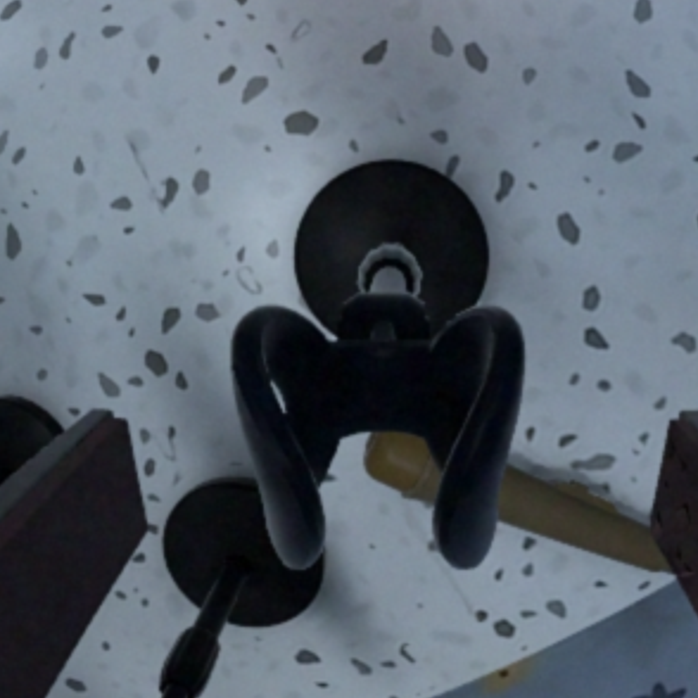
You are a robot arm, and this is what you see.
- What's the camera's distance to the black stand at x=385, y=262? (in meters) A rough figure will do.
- Approximately 0.22 meters.
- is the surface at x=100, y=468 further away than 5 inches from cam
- Nope
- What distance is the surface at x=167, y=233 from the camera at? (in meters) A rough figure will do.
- Depth: 0.38 meters.
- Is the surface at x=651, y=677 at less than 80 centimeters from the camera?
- Yep
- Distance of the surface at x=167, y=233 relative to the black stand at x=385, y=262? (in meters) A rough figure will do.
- My estimate is 0.21 meters.
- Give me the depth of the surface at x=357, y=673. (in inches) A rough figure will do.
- That's 17 inches.
